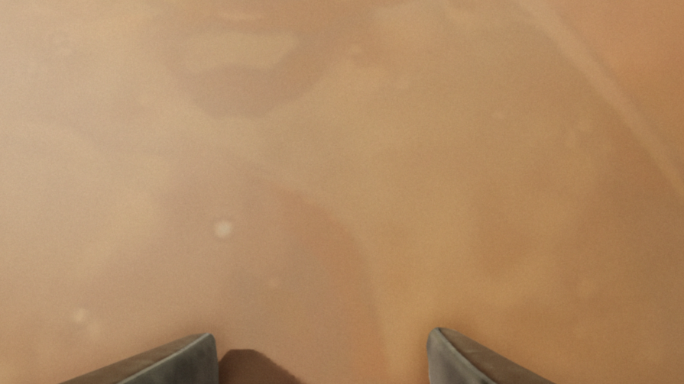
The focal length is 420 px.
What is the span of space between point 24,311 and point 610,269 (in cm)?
12.4

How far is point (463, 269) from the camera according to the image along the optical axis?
89mm

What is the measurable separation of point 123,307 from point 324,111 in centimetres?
6.1

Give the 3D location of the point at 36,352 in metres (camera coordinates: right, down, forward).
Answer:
(-0.063, 0.033, 0.086)

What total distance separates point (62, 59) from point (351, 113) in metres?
0.071

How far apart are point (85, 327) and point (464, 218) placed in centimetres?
8.3

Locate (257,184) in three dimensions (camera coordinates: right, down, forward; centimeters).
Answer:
(-1.9, -0.2, 9.5)

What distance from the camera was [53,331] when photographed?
87 millimetres

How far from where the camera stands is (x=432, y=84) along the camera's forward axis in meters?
0.100

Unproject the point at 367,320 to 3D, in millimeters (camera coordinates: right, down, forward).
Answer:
(5, 27, 87)

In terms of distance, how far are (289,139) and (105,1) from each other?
6.0 centimetres

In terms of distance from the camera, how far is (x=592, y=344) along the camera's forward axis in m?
0.085

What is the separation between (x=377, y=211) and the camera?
0.093 metres

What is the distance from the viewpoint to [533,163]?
9.5 cm

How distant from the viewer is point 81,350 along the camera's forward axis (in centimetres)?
8.6

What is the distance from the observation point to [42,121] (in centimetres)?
9.9

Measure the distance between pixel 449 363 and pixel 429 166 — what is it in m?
0.045

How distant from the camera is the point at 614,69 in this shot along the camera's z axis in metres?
0.100
